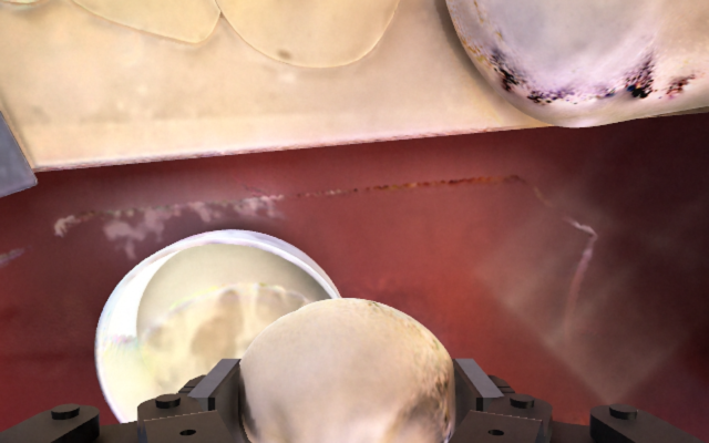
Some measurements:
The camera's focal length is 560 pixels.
the spot at pixel (14, 35) depth ... 26.8 centimetres
more remote of the spot at pixel (217, 393) and the spot at pixel (393, 126) ... the spot at pixel (393, 126)
the spot at pixel (206, 11)–the spot at pixel (14, 35) distance ... 9.3 centimetres
